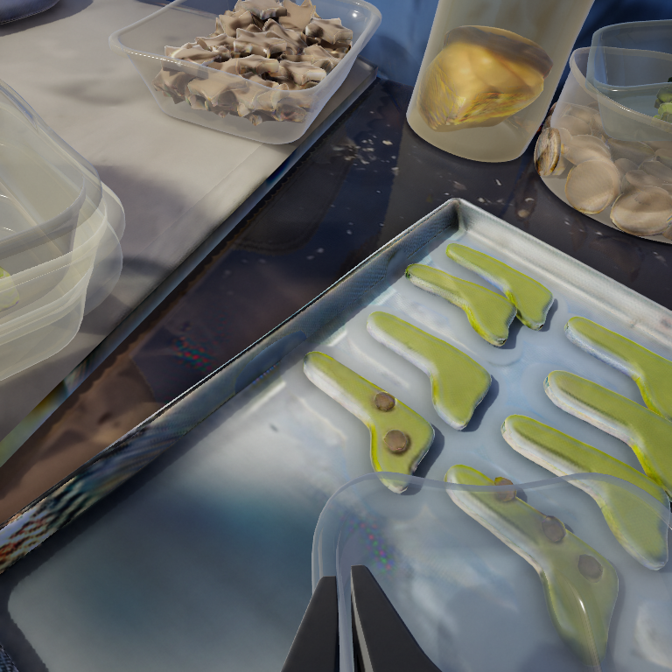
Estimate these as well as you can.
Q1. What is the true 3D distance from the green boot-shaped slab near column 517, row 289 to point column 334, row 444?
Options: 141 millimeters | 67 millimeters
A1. 141 millimeters

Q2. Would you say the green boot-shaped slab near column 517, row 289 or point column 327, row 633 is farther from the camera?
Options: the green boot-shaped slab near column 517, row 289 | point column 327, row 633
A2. the green boot-shaped slab near column 517, row 289

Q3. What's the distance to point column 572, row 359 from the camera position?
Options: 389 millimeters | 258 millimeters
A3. 258 millimeters

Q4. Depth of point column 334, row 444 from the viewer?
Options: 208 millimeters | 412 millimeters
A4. 208 millimeters

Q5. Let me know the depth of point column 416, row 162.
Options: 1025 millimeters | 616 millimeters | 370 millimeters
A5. 370 millimeters

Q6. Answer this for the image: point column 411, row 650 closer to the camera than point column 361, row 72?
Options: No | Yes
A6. Yes

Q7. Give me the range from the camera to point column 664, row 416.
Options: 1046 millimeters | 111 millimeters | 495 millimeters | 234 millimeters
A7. 234 millimeters

